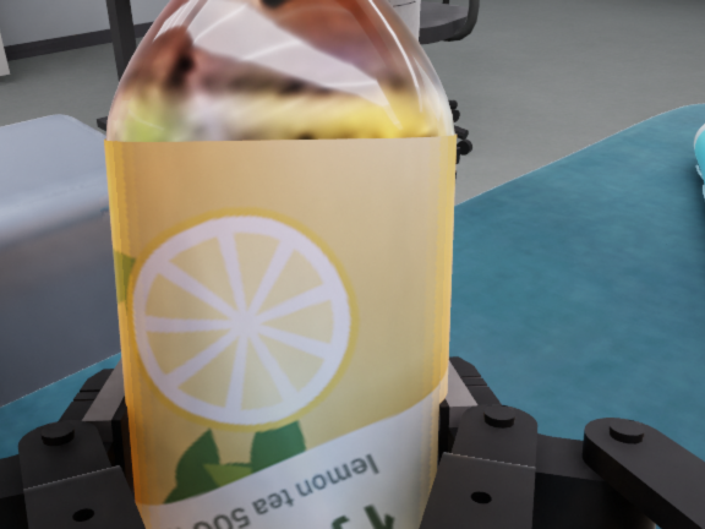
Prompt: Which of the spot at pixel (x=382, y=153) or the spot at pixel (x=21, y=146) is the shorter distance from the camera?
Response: The spot at pixel (x=382, y=153)

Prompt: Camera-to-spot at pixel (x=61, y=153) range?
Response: 56.5 cm

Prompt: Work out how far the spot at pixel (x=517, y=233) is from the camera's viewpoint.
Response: 51.8 cm

